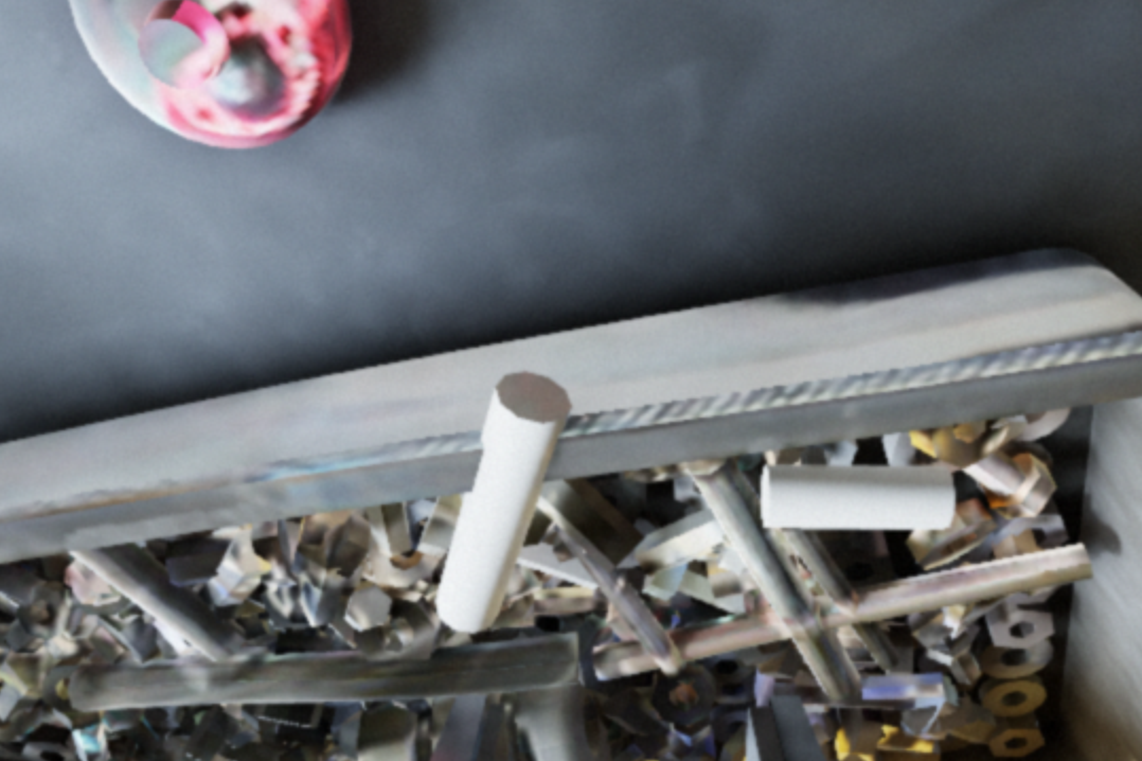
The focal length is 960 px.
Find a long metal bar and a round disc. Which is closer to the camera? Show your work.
Long metal bar: pixel (361, 683), depth ≈ 23.3 cm
Round disc: pixel (240, 18), depth ≈ 14.3 cm
Comparison: 14.3 < 23.3
Closer: round disc
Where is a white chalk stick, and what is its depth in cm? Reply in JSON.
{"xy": [520, 461], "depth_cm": 15.2}
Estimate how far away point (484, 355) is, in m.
0.20
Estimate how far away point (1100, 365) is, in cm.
14.2
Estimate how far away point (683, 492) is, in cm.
21.5
